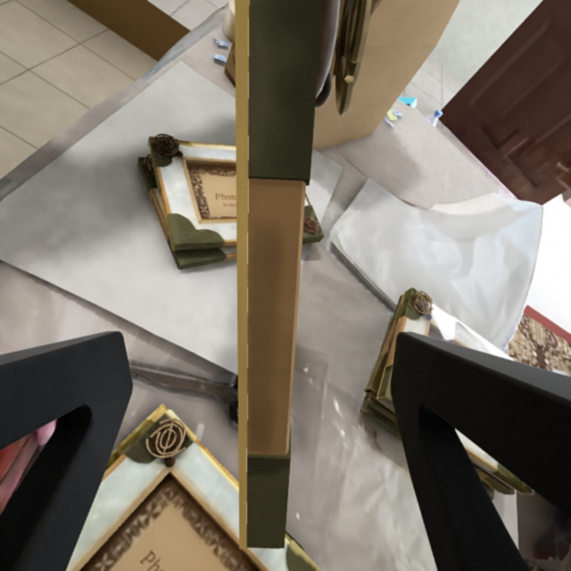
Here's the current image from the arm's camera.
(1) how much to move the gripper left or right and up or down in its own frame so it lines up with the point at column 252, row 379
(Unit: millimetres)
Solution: Move the gripper 4mm left and 18mm down.
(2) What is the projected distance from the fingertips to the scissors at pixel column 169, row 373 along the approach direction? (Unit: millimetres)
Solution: Roughly 271mm ahead of the tips.
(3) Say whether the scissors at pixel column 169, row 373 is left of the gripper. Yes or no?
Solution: yes
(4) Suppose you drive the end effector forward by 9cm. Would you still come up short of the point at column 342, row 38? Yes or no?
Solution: no
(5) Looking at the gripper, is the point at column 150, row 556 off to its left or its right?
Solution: Pretty sure it's left.
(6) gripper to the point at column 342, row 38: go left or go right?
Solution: Right.
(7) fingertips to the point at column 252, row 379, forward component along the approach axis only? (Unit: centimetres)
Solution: That'd be 1.7cm.
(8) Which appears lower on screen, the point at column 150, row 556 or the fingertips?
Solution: In the picture, the point at column 150, row 556 appears lower than the fingertips.
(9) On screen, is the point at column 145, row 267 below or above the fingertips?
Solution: In the image, the point at column 145, row 267 is above the fingertips.
